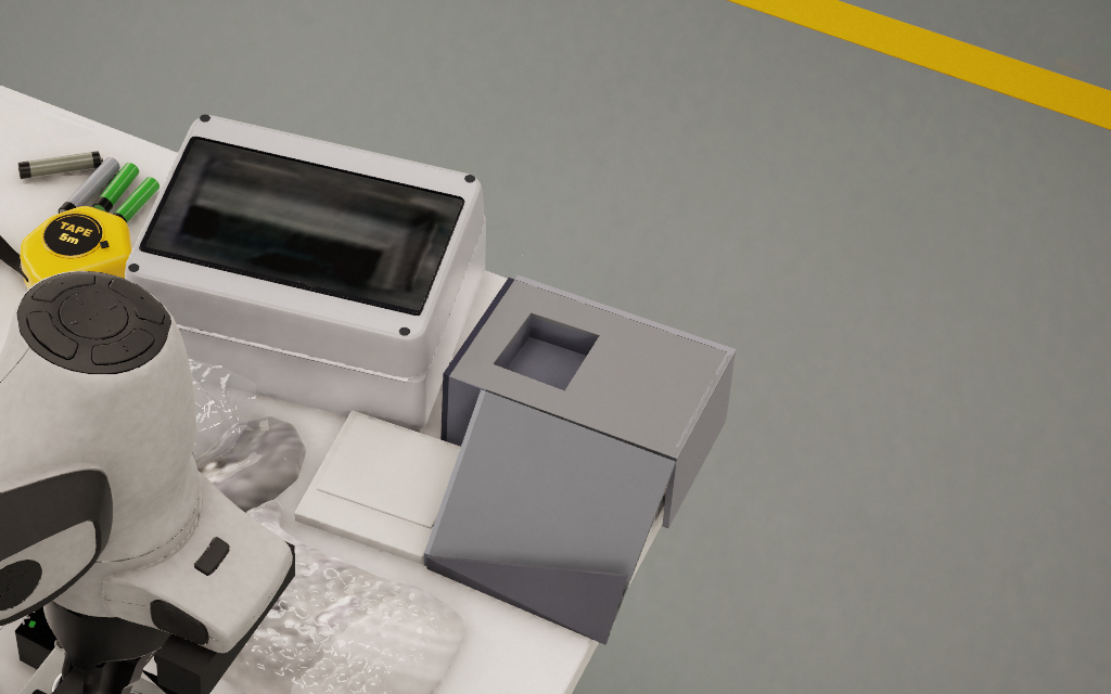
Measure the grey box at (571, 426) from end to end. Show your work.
True span ≈ 19.1 cm
Edges: (498, 599), (621, 310)
Span in the image = √((621 - 498)² + (599 - 310)²) = 314 px
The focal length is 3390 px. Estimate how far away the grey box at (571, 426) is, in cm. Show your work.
Distance from the camera = focal length × true span / span in the image = 3390 × 19.1 / 314 = 206.2 cm
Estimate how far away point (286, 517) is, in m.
1.978
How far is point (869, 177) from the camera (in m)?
3.153
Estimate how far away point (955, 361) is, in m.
3.013
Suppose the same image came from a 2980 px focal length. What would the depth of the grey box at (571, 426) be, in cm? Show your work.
Distance from the camera = focal length × true span / span in the image = 2980 × 19.1 / 314 = 181.3 cm
